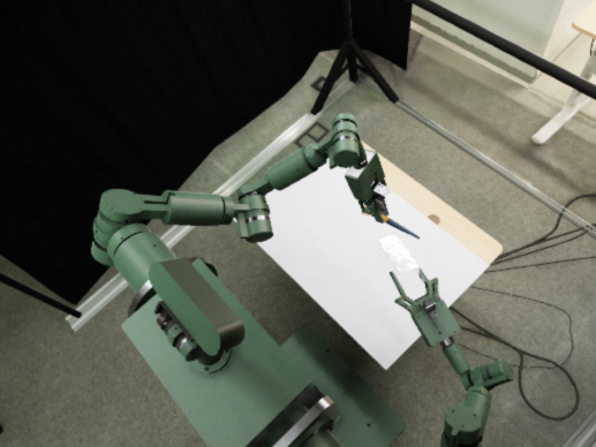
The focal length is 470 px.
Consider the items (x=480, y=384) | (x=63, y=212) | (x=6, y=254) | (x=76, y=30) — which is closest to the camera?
(x=480, y=384)

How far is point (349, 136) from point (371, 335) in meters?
0.766

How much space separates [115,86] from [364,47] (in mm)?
1583

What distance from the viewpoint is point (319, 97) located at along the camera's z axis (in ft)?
8.896

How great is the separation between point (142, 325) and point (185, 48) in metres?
1.792

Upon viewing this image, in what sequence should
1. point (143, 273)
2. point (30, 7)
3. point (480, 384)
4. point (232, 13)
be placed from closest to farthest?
point (143, 273)
point (480, 384)
point (30, 7)
point (232, 13)

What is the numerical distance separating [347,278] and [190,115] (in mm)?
1370

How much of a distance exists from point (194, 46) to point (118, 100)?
1.507ft

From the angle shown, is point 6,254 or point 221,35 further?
point 221,35

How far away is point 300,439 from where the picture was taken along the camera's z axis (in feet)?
2.265

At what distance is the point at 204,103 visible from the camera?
251.9cm

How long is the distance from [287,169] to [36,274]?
1.626 meters

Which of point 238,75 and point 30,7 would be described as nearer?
point 30,7

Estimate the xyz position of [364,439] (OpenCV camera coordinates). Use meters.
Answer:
(0.241, 0.775, 1.632)

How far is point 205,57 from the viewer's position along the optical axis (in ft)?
7.574

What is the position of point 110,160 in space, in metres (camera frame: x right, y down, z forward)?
(-0.869, -0.289, 2.177)

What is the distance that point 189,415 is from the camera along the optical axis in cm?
69.8

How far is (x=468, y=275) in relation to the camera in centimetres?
154.4

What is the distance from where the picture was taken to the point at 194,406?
70.3 cm

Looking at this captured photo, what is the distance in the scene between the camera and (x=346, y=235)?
168.9cm

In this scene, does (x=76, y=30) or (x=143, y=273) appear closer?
(x=143, y=273)

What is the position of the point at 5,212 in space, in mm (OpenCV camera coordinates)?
(-1181, -43, 1891)

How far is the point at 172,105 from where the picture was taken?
2327 mm
